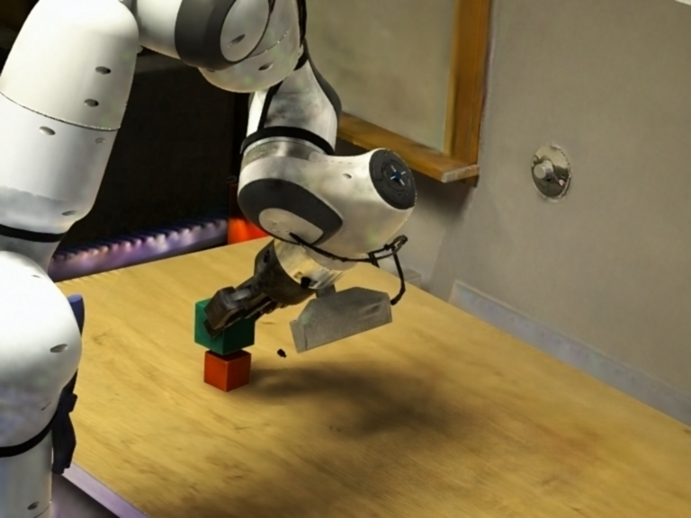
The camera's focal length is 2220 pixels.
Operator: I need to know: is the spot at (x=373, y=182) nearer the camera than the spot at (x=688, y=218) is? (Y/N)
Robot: Y.
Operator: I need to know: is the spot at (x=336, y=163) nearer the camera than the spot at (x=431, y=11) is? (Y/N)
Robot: Y.
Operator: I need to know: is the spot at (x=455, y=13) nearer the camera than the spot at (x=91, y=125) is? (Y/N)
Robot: N.
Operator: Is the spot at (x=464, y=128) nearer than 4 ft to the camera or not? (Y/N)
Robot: N.
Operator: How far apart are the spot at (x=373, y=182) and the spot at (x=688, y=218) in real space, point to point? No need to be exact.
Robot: 3 ft.
